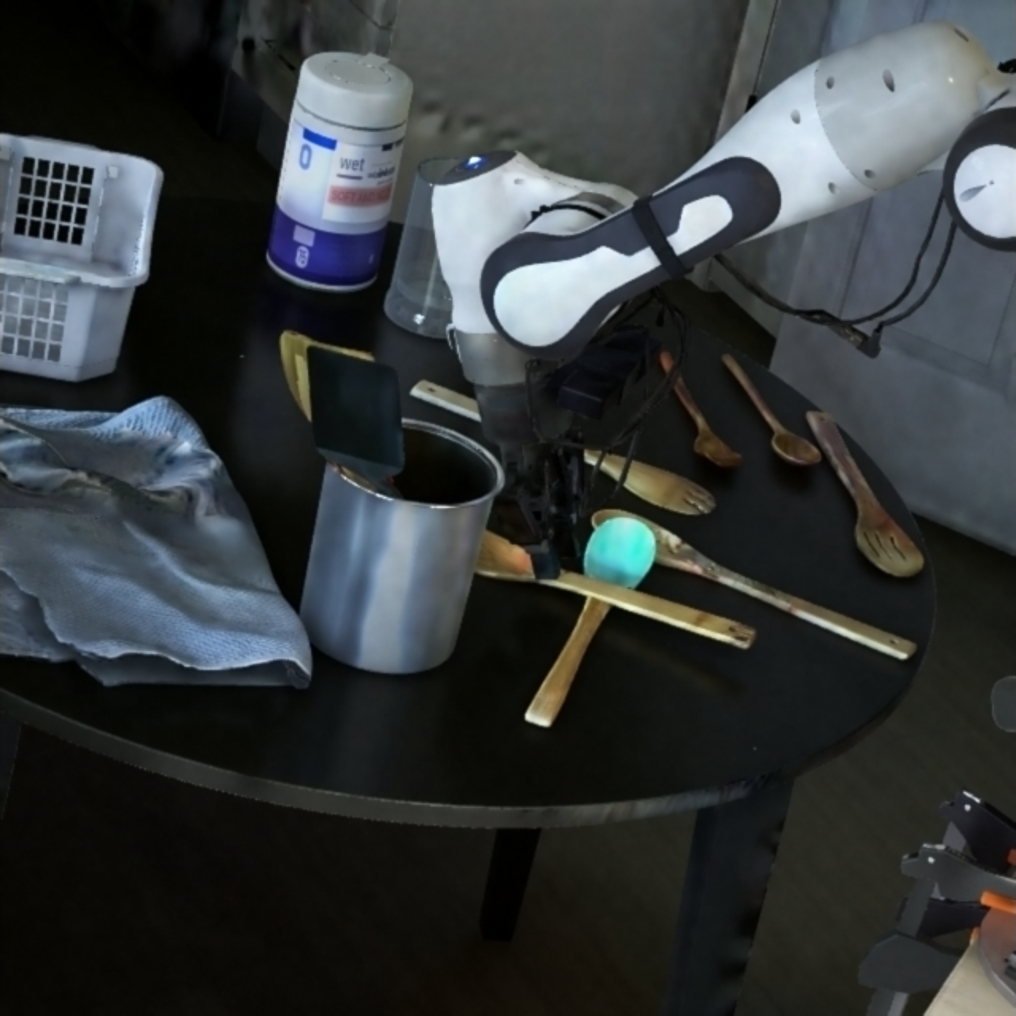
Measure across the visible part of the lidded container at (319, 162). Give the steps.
True size ≈ 11.0 cm
Opposite edges: (278, 187), (390, 210)
Size in pixels = sqrt((390 - 278)^2 + (210 - 187)^2) = 114 px
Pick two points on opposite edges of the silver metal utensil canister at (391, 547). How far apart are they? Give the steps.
True size ≈ 20.6 cm
Opposite edges: (355, 666), (429, 424)
Size in pixels = sqrt((429 - 355)^2 + (666 - 424)^2) = 253 px
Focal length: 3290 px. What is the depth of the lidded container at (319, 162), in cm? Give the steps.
Distance = focal length * true size / size in pixels = 3290 * 11.0 / 114 = 317.5 cm
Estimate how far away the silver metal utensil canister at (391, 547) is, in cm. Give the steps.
Distance = focal length * true size / size in pixels = 3290 * 20.6 / 253 = 267.9 cm
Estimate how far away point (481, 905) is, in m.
3.662
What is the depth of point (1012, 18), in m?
4.343
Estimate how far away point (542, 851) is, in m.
3.779
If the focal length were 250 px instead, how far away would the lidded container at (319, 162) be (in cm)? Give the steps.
Distance = focal length * true size / size in pixels = 250 * 11.0 / 114 = 24.1 cm
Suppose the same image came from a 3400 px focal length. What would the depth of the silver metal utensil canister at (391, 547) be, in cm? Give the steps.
Distance = focal length * true size / size in pixels = 3400 * 20.6 / 253 = 276.8 cm
